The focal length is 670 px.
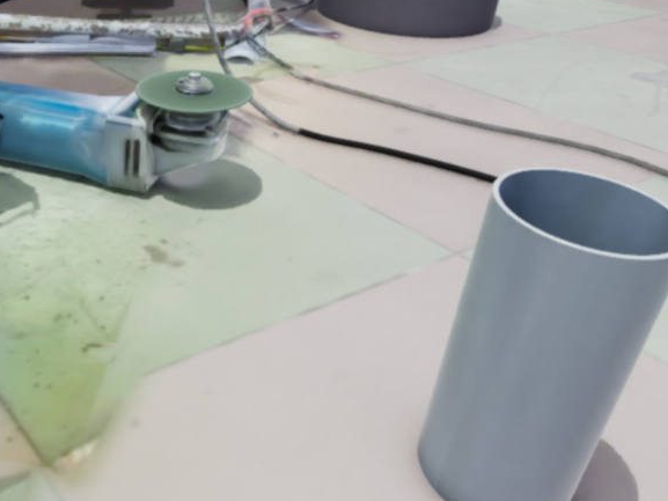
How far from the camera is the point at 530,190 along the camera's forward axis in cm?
28.1

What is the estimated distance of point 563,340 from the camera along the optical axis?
0.816ft

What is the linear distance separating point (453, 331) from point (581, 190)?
0.072m

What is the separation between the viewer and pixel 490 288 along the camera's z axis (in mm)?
257

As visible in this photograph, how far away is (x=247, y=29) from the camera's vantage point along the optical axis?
0.751 m

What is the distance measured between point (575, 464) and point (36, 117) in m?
0.379

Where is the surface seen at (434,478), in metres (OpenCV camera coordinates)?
(0.037, 0.092, 0.309)

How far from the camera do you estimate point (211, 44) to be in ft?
2.446

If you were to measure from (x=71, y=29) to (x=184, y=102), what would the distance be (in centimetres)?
38.3

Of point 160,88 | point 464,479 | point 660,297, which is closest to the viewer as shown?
point 660,297

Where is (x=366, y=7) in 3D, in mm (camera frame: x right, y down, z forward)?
(39, -326, 895)

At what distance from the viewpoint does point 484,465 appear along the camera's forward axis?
0.941ft

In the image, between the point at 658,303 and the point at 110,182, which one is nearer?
the point at 658,303

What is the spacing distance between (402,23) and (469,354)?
70.7 cm

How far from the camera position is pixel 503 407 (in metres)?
0.271

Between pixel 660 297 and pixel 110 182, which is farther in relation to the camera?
pixel 110 182

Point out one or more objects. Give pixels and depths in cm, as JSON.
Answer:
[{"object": "blue angle grinder", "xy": [90, 142], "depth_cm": 44.6}, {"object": "grey pipe", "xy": [504, 390], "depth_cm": 26.7}]

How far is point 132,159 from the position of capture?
44.7 cm
